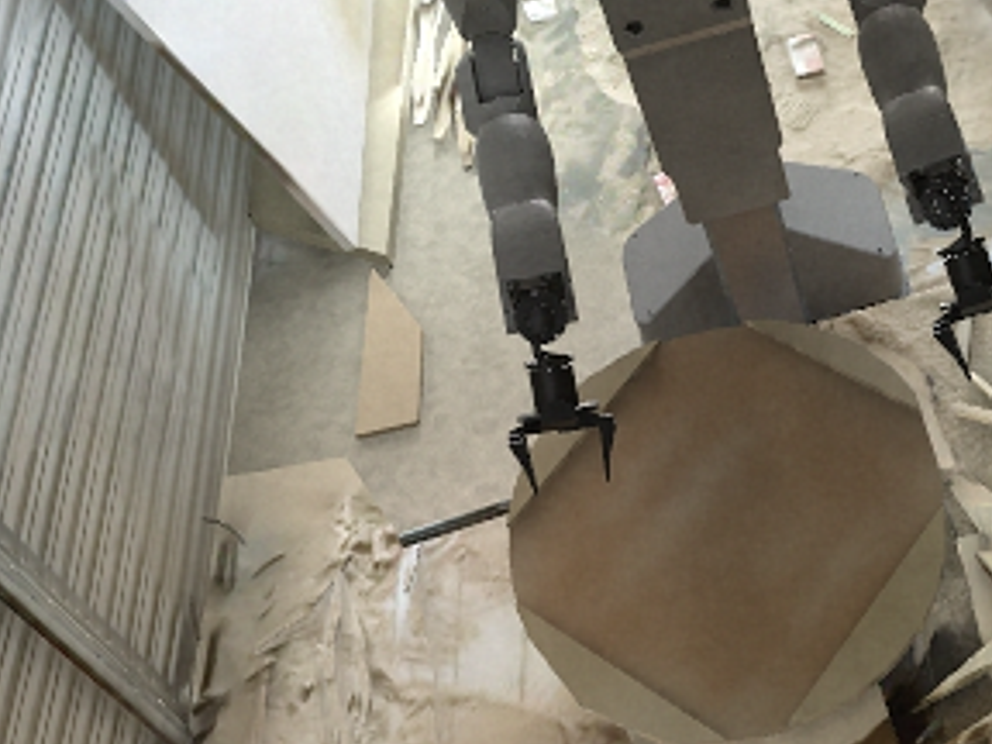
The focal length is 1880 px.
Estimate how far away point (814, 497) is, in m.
2.502
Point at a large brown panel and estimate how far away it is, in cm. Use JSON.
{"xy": [752, 563], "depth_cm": 246.3}
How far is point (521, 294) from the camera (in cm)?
245.6
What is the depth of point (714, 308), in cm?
332.8
